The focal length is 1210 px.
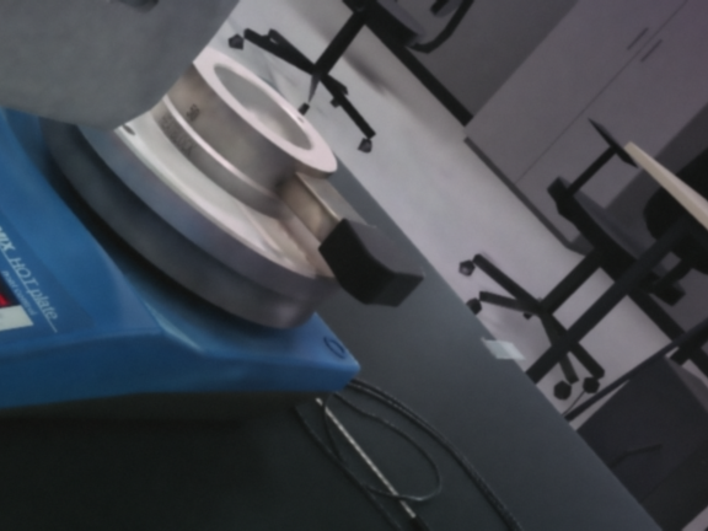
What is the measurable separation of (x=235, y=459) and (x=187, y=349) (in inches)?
4.14

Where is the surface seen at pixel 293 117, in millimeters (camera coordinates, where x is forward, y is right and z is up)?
(510, -26, 63)

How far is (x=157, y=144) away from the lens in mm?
447

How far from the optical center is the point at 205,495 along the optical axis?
0.473 meters

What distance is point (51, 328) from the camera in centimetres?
37.4

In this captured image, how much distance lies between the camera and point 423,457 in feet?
2.188

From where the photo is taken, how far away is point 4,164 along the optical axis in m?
0.421

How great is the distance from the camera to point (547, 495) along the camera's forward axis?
76.5 centimetres

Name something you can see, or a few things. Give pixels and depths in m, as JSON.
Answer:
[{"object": "thin metal rod", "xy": [389, 489], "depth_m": 0.594}, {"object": "silver metal heating block", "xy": [277, 198], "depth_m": 0.469}]

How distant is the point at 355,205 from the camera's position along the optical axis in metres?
0.991

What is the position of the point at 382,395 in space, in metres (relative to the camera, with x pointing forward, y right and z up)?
(0.691, 0.016, -0.074)

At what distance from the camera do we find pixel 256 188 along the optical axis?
1.515ft

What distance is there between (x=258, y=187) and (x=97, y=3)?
16.8 centimetres

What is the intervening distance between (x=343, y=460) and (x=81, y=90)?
30.6 centimetres

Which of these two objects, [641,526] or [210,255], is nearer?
[210,255]

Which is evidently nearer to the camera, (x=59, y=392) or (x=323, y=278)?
(x=59, y=392)

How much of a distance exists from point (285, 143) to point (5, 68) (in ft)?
0.591

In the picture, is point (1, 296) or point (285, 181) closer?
point (1, 296)
